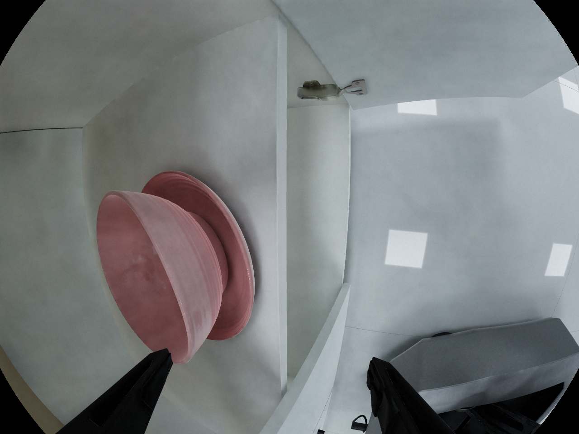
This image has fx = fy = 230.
**Question:** What distance is the point at (244, 337) from the camera at?
**Answer:** 20.8 cm

**Question:** What is the direct line distance between the white cabinet door at (320, 375) and the point at (244, 337)?
**Answer:** 20.0 cm

**Question:** What depth does the camera see the white cabinet door at (320, 375) at?
**Answer:** 30.9 cm

**Question:** What is the Euclidean distance between the point at (169, 351) and the pink bowl at (172, 309)?
**Answer:** 5.3 cm

**Question:** From where this photo was taken, how far away is the pink bowl at (172, 309)?
**Answer:** 20.0 cm

